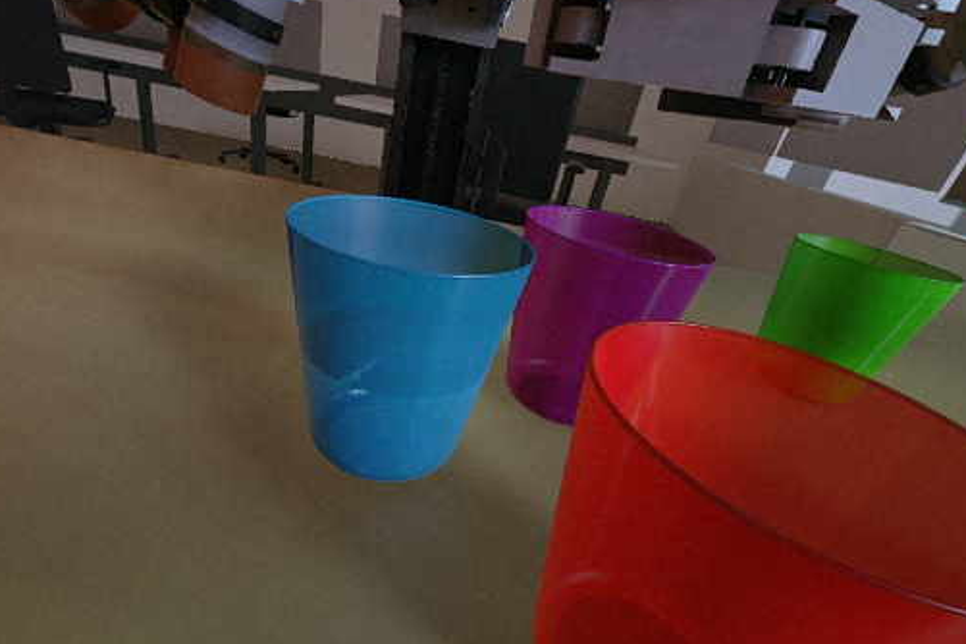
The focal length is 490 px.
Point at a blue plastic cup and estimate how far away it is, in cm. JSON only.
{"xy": [432, 319], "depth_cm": 12.8}
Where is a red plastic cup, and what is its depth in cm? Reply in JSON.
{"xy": [905, 546], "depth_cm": 10.0}
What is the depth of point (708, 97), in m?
0.229
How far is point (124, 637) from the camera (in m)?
0.116
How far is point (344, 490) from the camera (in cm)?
16.7
